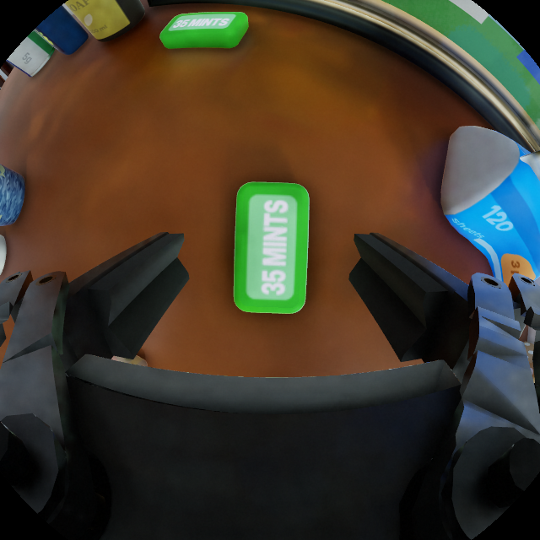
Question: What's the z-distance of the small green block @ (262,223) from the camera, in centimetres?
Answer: That's 13.4 cm.

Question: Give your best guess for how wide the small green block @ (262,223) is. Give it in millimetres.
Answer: Looks like 43 mm.

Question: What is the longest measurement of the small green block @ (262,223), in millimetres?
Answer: It comes to about 79 mm.

